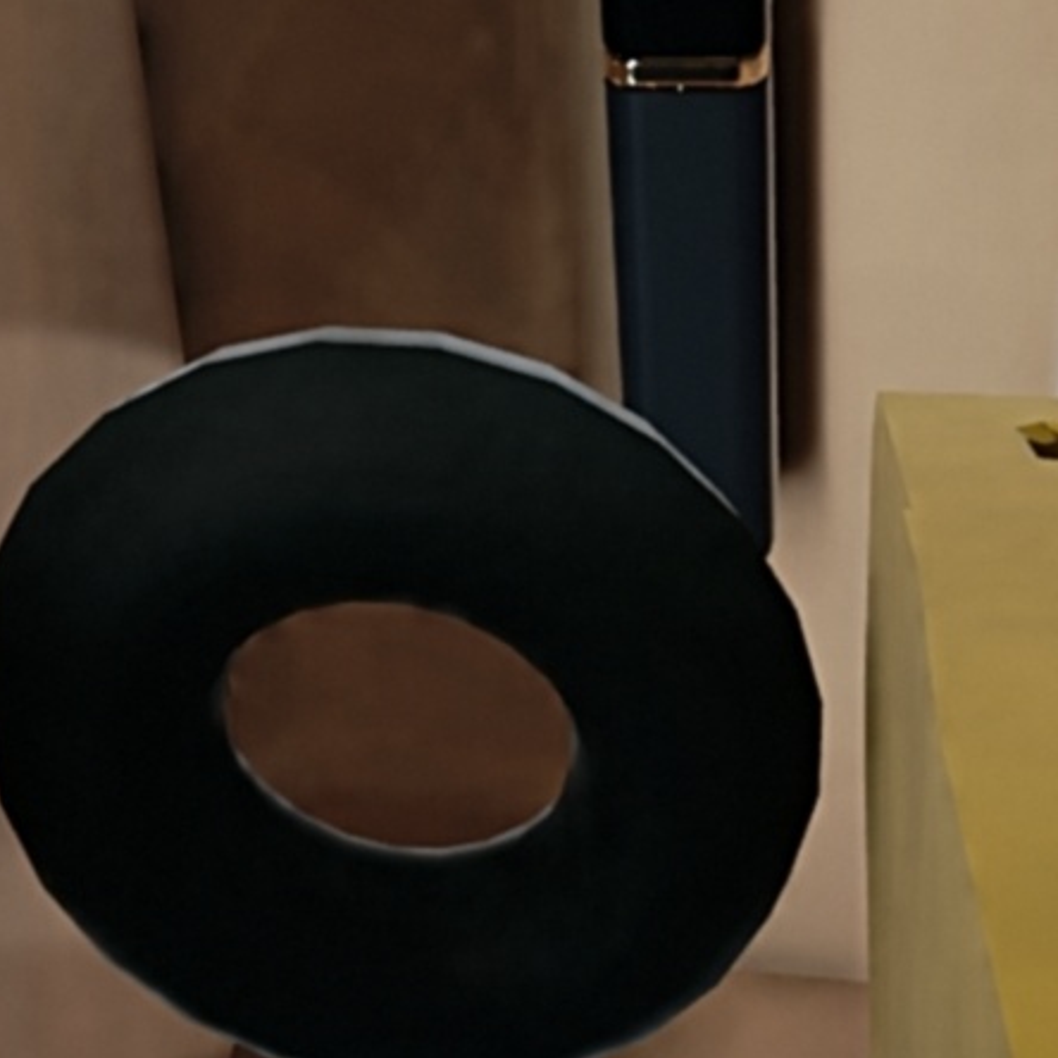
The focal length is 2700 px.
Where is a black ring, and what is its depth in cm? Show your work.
Pixel: (313, 982)
Endpoints: (14, 515), (778, 898)
Size in pixels = √((778 - 14)² + (898 - 515)²) = 855 px
Actual size ≈ 2.6 cm
Depth = focal length · actual size / size in pixels = 2700 · 2.6 / 855 = 8.2 cm
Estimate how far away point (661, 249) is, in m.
0.25
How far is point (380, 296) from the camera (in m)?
0.27
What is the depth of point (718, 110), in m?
0.24
